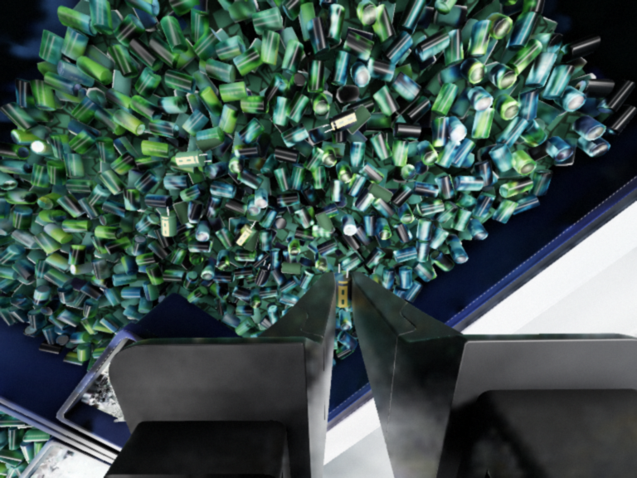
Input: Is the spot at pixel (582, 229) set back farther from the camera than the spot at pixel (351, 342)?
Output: no
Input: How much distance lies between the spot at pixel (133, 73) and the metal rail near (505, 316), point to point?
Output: 0.240 metres
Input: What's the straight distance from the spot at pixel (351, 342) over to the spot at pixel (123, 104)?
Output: 0.200 metres
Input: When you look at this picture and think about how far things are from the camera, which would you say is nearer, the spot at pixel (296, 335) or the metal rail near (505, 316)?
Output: the spot at pixel (296, 335)
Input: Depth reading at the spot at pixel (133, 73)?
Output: 0.138 metres
